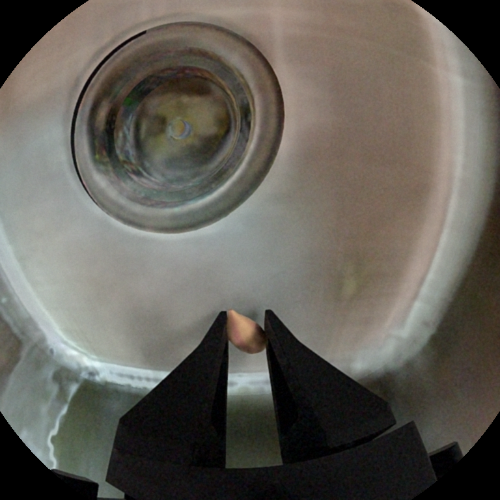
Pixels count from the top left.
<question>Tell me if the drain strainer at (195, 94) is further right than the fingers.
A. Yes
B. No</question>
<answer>B.</answer>
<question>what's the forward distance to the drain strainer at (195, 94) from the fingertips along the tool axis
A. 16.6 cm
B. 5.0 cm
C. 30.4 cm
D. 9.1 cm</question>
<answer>B.</answer>
